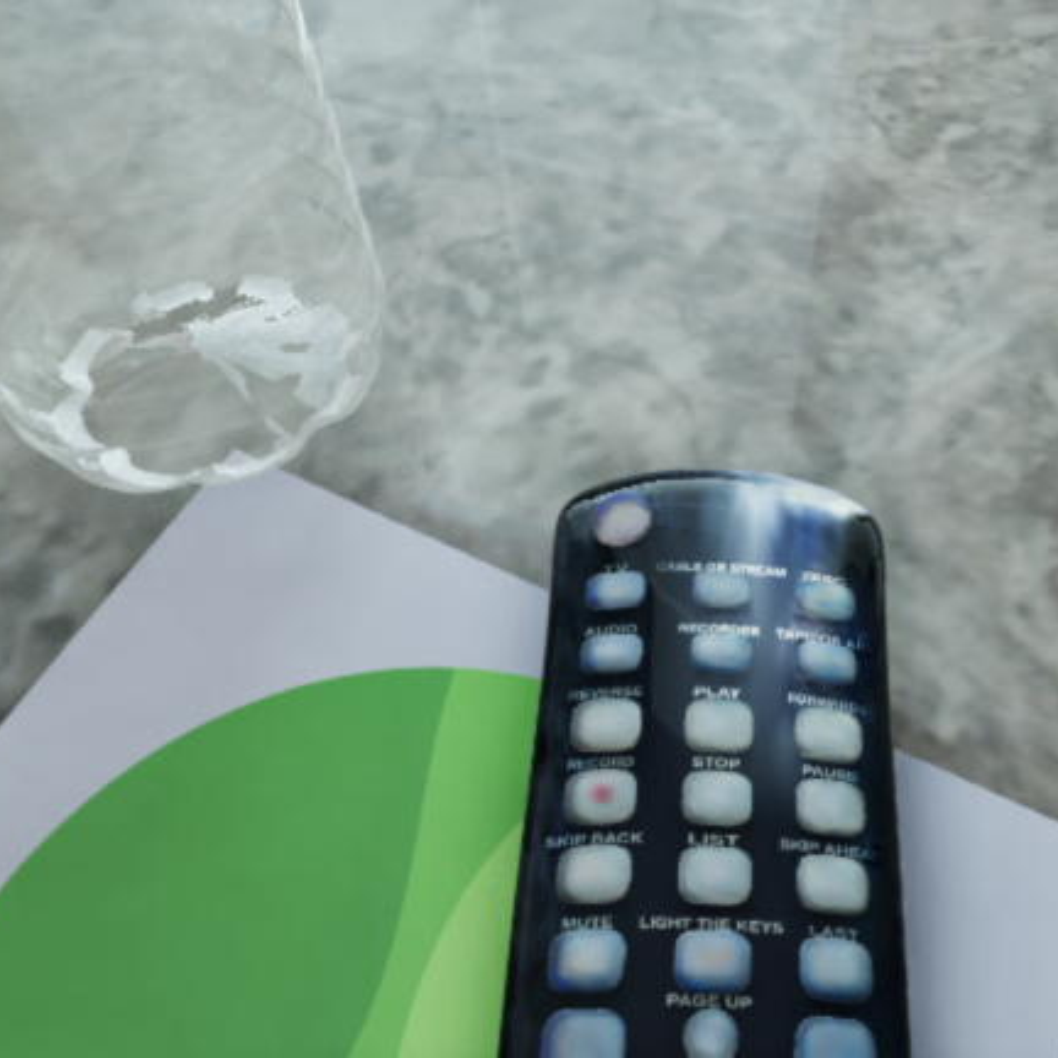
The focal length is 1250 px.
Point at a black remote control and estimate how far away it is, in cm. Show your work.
Pixel: (757, 704)
Opposite edges: (532, 762), (893, 762)
Size in pixels = 893 - 532 = 361 px
Real size ≈ 4.7 cm
Depth = focal length * real size / size in pixels = 1250 * 4.7 / 361 = 16.3 cm
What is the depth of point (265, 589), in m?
0.19
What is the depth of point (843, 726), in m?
0.16
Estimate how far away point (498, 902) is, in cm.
17.0
